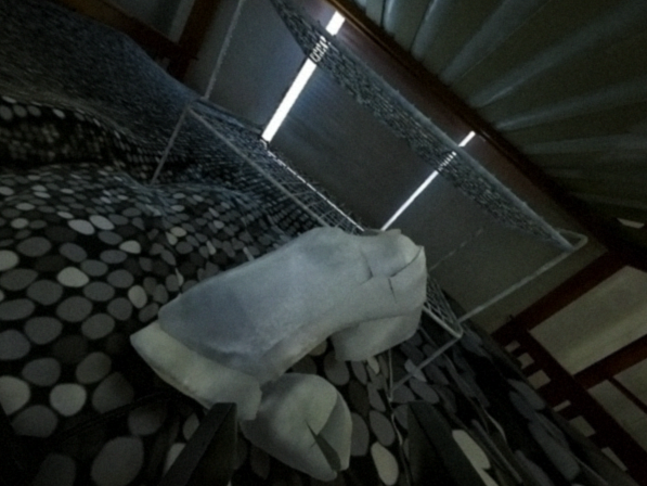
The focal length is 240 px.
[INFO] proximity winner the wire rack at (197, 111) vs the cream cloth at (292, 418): the cream cloth
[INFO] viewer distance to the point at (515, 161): 1031 mm
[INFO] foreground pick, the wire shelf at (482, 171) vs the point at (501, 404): the wire shelf at (482, 171)
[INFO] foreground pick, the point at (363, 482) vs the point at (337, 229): the point at (337, 229)
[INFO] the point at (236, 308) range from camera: 152 mm
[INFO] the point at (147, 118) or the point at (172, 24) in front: the point at (147, 118)
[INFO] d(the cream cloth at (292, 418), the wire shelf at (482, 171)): 338 mm
